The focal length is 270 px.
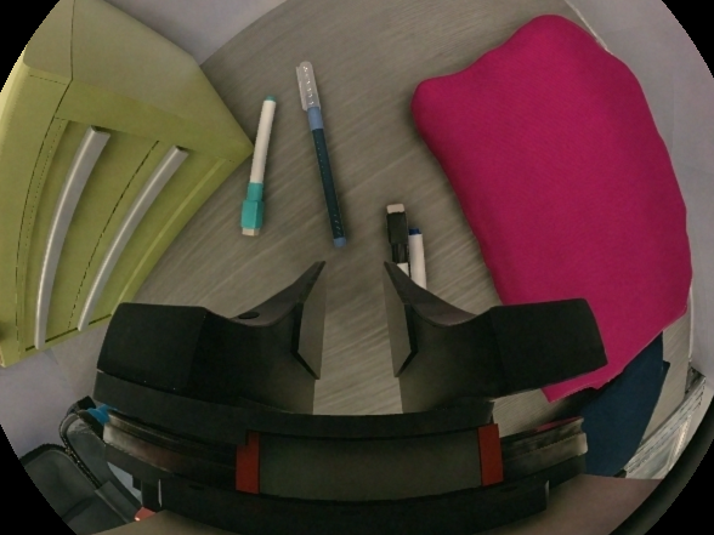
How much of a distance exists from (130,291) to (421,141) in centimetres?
32.1

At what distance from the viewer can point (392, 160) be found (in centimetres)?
18.1

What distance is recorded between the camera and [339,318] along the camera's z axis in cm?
20.8

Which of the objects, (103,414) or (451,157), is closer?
(451,157)

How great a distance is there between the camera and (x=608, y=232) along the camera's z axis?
137 mm

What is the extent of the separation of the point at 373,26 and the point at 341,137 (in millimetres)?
107

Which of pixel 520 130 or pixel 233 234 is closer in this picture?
pixel 520 130

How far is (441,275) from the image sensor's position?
0.627 ft

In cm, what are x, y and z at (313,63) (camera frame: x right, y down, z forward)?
(-3.5, -16.3, 17.4)

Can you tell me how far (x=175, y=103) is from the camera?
10.8 centimetres

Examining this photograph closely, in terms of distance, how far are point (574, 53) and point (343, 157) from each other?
207mm

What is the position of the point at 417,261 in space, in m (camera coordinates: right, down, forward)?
(0.040, -0.004, 0.181)

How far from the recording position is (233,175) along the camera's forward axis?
0.200 meters

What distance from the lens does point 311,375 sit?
0.112 meters

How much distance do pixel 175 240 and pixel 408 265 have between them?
0.212m

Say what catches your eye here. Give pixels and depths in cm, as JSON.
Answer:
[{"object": "white pen", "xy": [414, 244], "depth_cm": 17.9}, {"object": "folded magenta cloth", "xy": [516, 130], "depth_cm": 13.7}, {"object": "dark blue pen", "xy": [335, 221], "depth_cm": 18.5}, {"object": "green drawer cabinet", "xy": [101, 208], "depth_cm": 11.2}]

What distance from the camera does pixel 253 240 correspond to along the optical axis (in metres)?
0.207

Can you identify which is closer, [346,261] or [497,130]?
[497,130]
